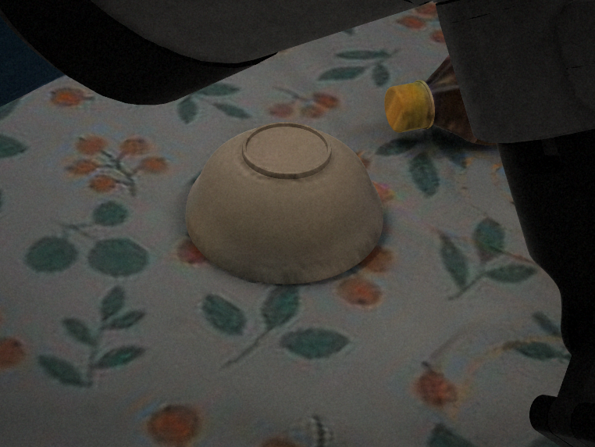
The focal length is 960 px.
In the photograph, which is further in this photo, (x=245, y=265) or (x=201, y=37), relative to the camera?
(x=245, y=265)

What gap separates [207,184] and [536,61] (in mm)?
306

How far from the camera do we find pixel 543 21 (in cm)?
27.1

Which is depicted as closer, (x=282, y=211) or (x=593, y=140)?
(x=593, y=140)

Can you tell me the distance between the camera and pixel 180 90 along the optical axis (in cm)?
26.4

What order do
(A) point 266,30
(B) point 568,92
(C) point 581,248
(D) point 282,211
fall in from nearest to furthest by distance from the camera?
(A) point 266,30 < (B) point 568,92 < (C) point 581,248 < (D) point 282,211

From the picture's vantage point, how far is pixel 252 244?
537mm

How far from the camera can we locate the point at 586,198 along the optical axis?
0.290 metres

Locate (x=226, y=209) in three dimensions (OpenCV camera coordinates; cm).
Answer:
(-4.0, -0.8, 54.1)

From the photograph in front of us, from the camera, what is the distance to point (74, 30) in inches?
9.28

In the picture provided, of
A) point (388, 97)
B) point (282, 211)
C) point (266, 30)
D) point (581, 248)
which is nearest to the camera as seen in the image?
point (266, 30)

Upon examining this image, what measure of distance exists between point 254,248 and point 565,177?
0.269 meters

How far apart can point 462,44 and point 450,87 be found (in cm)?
33.6

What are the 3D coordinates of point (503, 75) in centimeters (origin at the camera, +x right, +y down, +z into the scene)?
(6.1, -4.4, 28.5)

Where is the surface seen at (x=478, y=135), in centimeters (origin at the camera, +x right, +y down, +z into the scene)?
(5.8, -2.8, 31.1)

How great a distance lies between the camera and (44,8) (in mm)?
233

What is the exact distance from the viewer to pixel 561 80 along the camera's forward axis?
274mm

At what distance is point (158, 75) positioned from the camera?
0.250 metres

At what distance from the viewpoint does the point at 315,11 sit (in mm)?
225

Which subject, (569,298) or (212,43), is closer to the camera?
(212,43)

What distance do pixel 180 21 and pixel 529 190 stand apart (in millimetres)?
132

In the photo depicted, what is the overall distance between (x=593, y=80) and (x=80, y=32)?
0.139 meters

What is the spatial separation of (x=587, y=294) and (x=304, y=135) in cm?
29.0
